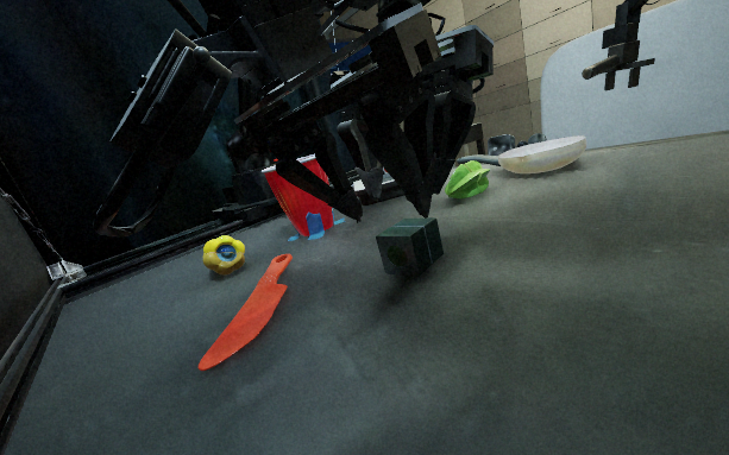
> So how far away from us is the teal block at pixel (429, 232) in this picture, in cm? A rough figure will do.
~26 cm
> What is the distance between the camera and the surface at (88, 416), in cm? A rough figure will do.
~19 cm
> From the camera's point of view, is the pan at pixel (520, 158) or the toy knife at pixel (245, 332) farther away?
The pan
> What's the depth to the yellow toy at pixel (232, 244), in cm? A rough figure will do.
~40 cm
